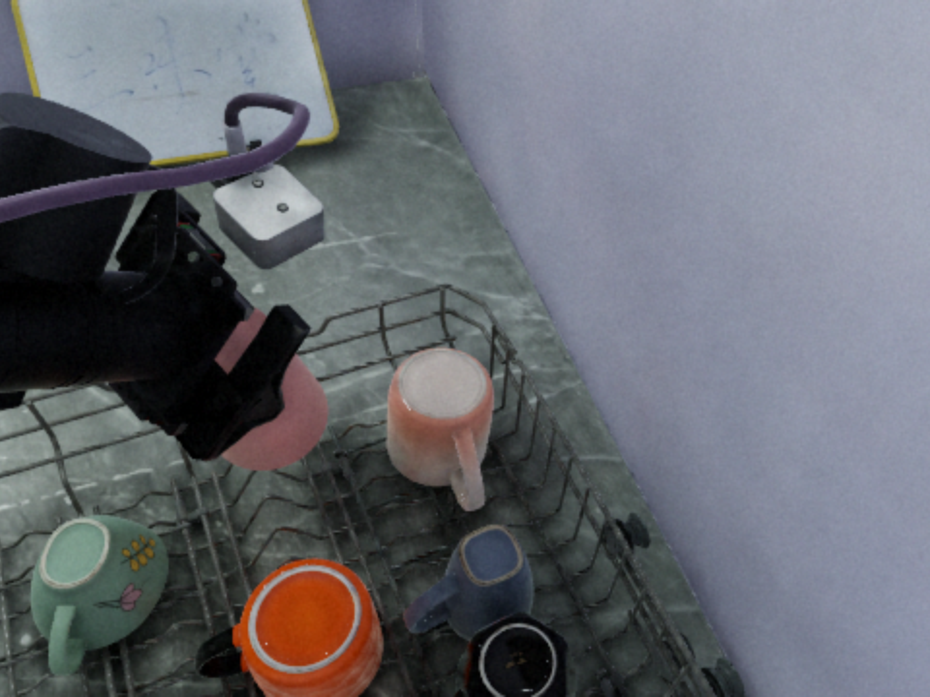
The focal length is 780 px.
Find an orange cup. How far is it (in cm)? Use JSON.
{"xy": [291, 616], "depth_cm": 51.2}
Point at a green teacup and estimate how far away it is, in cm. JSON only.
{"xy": [80, 593], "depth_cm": 52.3}
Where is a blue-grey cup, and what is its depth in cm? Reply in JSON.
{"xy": [491, 581], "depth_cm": 53.3}
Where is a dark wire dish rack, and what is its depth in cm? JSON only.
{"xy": [731, 684], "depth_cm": 52.3}
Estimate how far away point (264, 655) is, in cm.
49.2
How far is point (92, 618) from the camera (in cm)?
53.4
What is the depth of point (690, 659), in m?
0.52
